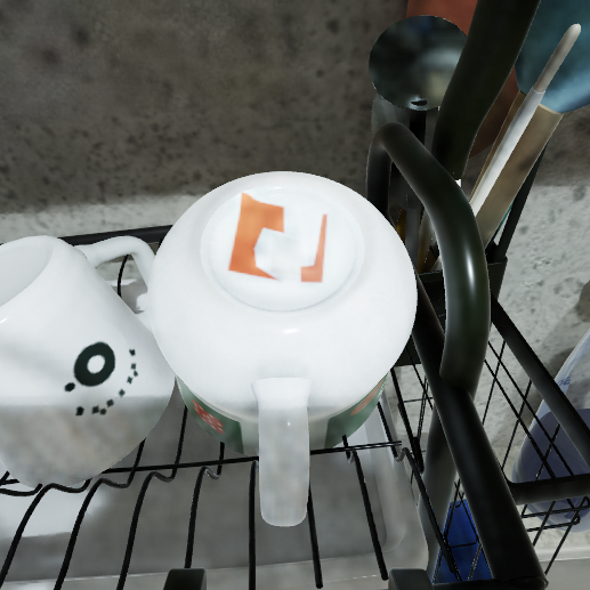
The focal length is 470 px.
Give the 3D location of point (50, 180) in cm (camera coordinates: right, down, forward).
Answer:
(-18.0, -8.4, 34.2)

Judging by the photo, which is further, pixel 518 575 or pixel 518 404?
pixel 518 404

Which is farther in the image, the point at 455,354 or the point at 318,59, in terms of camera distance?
the point at 318,59

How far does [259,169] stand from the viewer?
345mm

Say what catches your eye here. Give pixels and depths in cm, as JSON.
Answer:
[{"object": "white cup", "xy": [30, 330], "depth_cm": 18.0}, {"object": "big white mug", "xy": [292, 296], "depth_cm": 17.5}]

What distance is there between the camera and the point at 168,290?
0.179 meters

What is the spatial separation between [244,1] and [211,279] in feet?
0.665

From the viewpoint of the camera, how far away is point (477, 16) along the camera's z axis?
0.173 metres

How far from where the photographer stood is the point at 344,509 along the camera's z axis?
24.0cm

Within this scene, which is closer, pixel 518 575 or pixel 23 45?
pixel 518 575

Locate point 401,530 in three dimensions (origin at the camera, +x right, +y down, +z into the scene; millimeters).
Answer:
(48, 106, 217)

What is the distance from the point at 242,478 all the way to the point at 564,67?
245 millimetres

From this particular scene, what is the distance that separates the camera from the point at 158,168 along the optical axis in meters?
0.341

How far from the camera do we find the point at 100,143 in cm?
32.8

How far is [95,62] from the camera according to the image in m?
0.297

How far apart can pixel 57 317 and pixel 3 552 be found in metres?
0.136

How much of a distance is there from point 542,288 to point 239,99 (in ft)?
0.990

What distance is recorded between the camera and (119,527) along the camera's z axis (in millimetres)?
238
